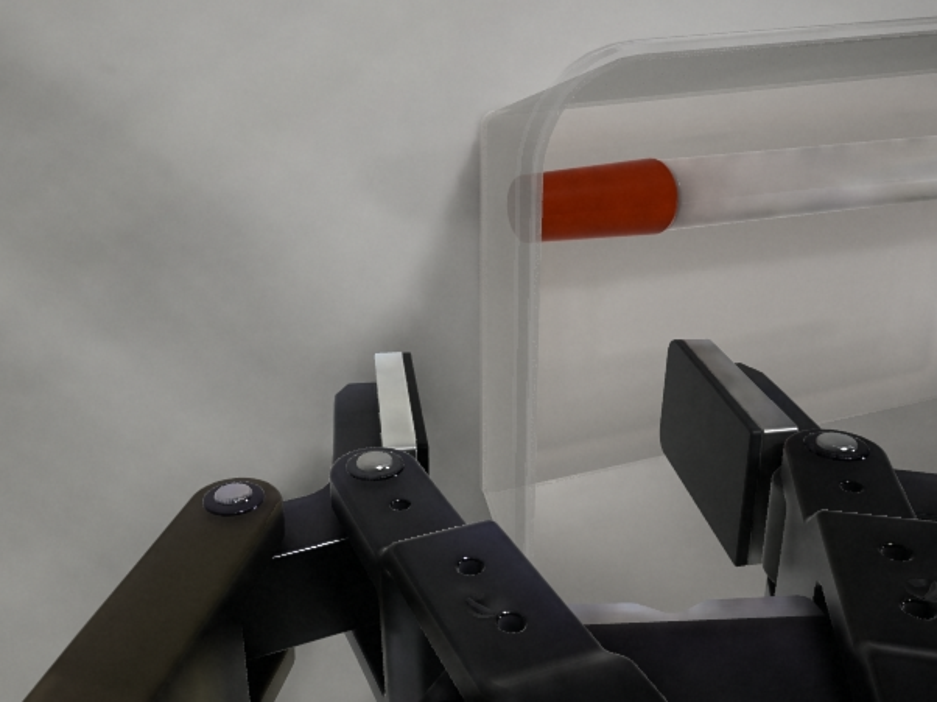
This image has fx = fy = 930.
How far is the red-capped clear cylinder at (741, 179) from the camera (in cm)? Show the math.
True size ≈ 1.4 cm
Opposite edges: (739, 152), (745, 220)
Apparent size = √((745 − 739)² + (220 − 152)²) = 68 px
Depth = focal length × true size / apparent size = 930 × 1.4 / 68 = 19.1 cm
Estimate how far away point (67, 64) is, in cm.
16.0
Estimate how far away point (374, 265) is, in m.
0.190
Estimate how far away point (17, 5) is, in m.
0.155
